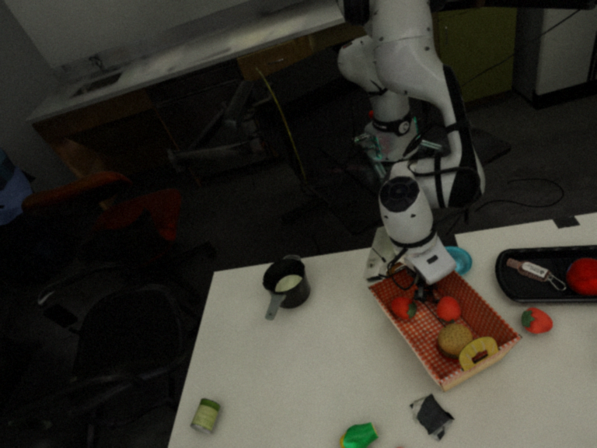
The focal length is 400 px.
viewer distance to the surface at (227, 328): 4 feet
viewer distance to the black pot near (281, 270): 4 feet
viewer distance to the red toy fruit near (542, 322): 3 feet
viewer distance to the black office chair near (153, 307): 6 feet
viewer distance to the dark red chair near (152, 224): 6 feet
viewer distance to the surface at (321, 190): 5 feet
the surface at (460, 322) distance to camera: 3 feet
